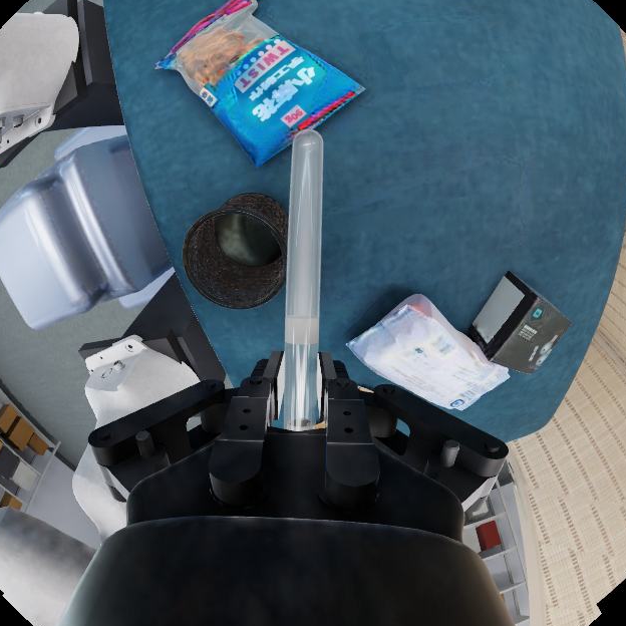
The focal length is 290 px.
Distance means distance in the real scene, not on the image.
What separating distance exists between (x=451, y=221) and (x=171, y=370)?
1.329 ft

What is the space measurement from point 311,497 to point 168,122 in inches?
12.83

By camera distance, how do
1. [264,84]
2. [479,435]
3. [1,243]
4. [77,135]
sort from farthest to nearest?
[77,135], [1,243], [264,84], [479,435]

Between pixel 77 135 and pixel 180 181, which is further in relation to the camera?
pixel 77 135

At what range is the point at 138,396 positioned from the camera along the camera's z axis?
31.0cm

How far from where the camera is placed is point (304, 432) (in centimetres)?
8.5

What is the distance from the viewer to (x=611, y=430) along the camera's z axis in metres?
0.43

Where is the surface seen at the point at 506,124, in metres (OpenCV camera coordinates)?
(0.213, -0.206, 0.220)

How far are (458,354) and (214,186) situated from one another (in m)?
0.31

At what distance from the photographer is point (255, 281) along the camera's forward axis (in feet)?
0.93

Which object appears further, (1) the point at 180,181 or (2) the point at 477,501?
(1) the point at 180,181

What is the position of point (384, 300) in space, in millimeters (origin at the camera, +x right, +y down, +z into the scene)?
(87, -15, 345)

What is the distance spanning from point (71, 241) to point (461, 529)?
0.47m

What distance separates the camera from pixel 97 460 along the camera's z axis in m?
0.06

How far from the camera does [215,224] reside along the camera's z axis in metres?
0.28

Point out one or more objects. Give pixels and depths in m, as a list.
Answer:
- black mesh holder (256, 238): 0.297 m
- black box (514, 327): 0.288 m
- clear tube (300, 396): 0.149 m

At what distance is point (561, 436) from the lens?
54.5 centimetres

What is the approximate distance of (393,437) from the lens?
0.11m
